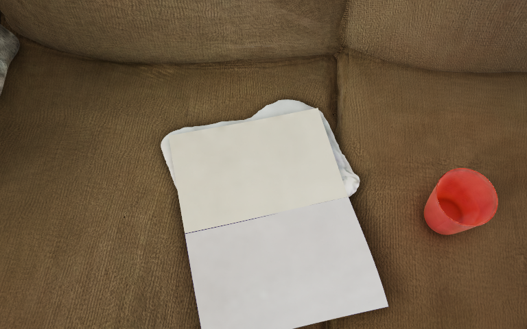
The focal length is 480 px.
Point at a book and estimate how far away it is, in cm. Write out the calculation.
Location: (307, 242)
Opposite edges: (186, 240), (353, 209)
Apparent size = sqrt((353 - 186)**2 + (240 - 209)**2) = 170 px
Actual size ~ 22.6 cm
Depth = focal length * actual size / apparent size = 480 * 22.6 / 170 = 63.8 cm
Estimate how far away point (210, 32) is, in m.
0.695
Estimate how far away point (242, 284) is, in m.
0.590
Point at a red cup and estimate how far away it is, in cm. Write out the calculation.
Location: (475, 201)
Opposite edges: (424, 211), (494, 188)
Apparent size = sqrt((494 - 424)**2 + (211 - 188)**2) = 74 px
Actual size ~ 9.3 cm
Depth = focal length * actual size / apparent size = 480 * 9.3 / 74 = 60.3 cm
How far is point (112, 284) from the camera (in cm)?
61.7
